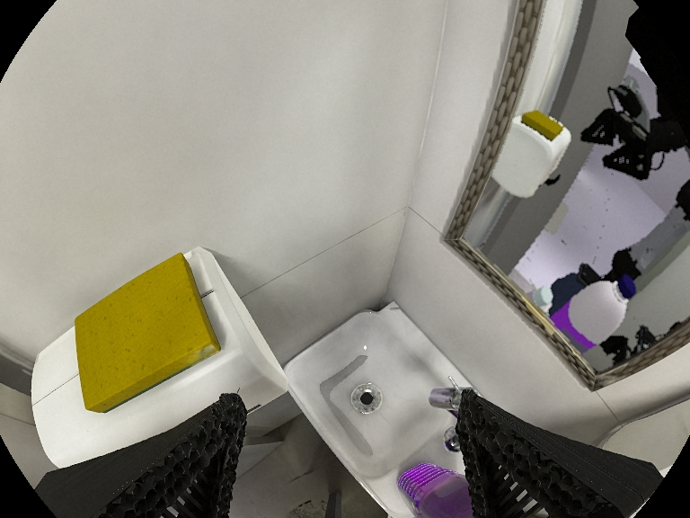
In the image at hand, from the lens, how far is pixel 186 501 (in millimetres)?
45

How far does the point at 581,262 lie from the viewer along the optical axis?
0.186 meters

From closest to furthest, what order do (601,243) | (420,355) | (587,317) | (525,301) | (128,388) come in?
(128,388), (601,243), (587,317), (525,301), (420,355)

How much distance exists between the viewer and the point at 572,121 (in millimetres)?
139

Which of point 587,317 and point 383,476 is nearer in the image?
point 587,317

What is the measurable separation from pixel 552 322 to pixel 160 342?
372mm

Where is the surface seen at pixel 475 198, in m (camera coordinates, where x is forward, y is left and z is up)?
(0.265, -0.144, 0.067)

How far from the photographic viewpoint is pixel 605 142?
0.121 meters

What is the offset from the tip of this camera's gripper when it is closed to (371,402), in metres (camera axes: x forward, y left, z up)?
(0.454, -0.058, -0.267)

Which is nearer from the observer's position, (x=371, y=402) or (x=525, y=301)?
(x=525, y=301)

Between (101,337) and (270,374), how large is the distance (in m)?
0.126

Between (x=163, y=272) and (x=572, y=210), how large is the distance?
332 mm

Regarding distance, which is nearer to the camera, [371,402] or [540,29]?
[540,29]

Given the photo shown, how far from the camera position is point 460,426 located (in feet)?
0.266

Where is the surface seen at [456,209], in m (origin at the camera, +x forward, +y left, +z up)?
(0.296, -0.133, 0.058)

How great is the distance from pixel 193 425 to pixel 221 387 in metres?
0.100

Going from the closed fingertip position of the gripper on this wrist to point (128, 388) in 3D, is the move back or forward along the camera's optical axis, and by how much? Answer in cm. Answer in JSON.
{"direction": "forward", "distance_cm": 1.8}

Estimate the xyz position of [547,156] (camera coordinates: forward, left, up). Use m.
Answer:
(0.175, -0.178, 0.090)

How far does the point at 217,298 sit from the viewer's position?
0.163m

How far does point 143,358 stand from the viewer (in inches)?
4.58

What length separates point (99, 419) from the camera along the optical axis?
0.344 ft

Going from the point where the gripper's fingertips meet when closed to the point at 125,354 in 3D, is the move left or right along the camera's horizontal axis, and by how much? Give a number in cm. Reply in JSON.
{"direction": "left", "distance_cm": 13.5}

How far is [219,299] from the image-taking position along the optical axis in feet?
0.536

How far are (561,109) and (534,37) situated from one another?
2.49 inches

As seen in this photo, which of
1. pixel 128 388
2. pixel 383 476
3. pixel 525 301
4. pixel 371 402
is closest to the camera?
pixel 128 388

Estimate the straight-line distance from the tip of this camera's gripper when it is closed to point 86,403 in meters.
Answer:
0.168

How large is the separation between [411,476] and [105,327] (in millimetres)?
458
